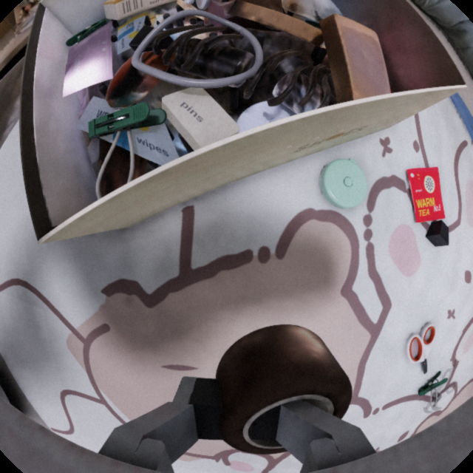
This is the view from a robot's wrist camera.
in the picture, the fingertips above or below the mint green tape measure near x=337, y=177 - Below.
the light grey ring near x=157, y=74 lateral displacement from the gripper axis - Left 4.9 cm.
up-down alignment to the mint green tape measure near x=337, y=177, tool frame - Up 11.6 cm.
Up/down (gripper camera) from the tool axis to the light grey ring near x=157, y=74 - Up.
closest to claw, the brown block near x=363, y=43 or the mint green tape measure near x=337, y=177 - The mint green tape measure.
